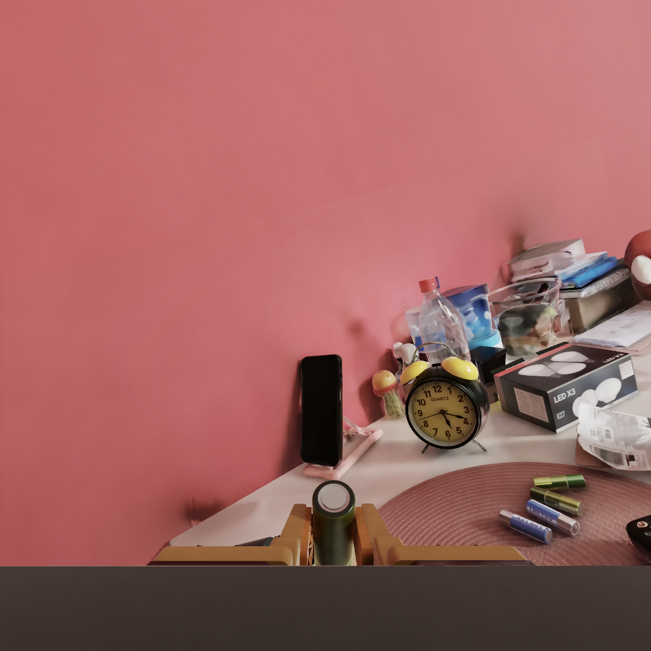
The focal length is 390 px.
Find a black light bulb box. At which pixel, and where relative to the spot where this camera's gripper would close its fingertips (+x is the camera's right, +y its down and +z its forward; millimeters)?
(553, 389), offset (305, 17, 394)

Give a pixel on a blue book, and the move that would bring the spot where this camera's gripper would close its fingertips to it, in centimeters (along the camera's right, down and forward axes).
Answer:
[596,272], offset (59.0, -18.6, 72.2)

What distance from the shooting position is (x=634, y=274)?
0.79m

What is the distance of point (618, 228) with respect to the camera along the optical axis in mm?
1190

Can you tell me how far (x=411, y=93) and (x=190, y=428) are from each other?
2.562ft

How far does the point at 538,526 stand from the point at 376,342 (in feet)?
1.45

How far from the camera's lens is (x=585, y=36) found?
1.12 m

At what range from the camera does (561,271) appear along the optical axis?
847 millimetres

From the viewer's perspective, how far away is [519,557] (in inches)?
3.01

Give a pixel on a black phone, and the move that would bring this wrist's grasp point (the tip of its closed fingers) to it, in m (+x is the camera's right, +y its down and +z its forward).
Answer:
[320, 385], offset (-0.011, 0.031, 0.518)

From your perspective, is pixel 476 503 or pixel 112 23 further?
pixel 112 23

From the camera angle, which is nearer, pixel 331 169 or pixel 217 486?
pixel 217 486

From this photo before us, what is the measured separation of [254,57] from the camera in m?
0.66

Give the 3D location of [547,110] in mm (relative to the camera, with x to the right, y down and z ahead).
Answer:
(585, -565, 1034)

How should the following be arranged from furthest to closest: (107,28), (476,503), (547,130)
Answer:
(547,130) > (107,28) > (476,503)

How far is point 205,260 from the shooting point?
0.62 metres

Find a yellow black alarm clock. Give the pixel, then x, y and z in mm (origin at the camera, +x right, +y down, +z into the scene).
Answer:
(443, 391), at (164, 91, 545)

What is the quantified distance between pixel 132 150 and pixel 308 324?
15.00 inches

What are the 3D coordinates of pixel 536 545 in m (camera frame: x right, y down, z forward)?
(0.201, 0.210, 0.375)

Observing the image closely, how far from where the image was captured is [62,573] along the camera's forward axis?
64mm

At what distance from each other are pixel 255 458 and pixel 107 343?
0.966ft
